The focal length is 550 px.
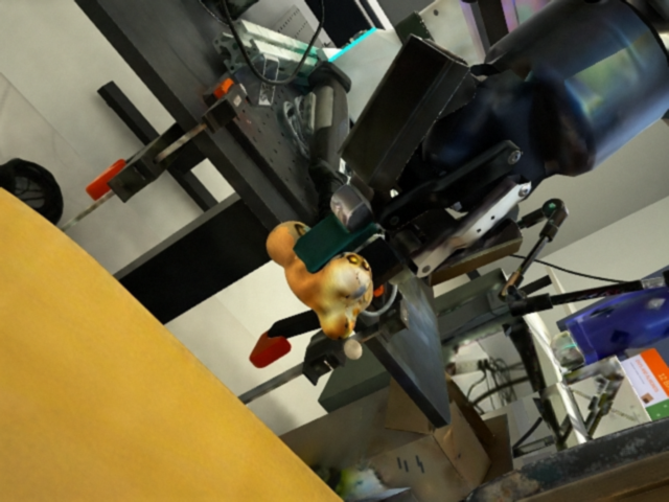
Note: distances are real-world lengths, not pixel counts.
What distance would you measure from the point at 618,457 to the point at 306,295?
134 millimetres

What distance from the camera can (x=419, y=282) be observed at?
83.8 centimetres

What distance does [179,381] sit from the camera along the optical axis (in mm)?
155

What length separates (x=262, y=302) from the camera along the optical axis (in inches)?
72.24

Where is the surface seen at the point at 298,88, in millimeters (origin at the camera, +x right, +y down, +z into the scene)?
(-49, -222, 754)

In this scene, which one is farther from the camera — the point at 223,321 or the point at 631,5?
the point at 223,321

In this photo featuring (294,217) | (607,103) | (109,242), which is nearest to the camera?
(607,103)

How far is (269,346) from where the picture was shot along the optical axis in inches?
26.82

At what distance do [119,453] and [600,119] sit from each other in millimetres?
213

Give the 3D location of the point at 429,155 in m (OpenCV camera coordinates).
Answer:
(0.042, -0.042, 0.245)

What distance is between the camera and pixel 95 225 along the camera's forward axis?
1350 mm

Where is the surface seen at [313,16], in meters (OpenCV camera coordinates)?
(-0.045, -0.497, 1.169)

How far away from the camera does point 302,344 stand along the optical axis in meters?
1.922

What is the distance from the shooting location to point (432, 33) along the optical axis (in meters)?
0.699

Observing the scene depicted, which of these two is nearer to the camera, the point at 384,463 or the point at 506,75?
the point at 506,75

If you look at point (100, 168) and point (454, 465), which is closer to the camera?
point (454, 465)

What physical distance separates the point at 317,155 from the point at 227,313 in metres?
1.122

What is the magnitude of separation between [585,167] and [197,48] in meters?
0.431

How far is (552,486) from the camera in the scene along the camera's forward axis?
208mm

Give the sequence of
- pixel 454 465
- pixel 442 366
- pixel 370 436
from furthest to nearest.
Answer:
pixel 370 436, pixel 454 465, pixel 442 366

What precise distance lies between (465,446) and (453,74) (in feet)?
3.352

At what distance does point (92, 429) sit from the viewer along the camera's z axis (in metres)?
0.125

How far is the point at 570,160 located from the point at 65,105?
151.8 centimetres
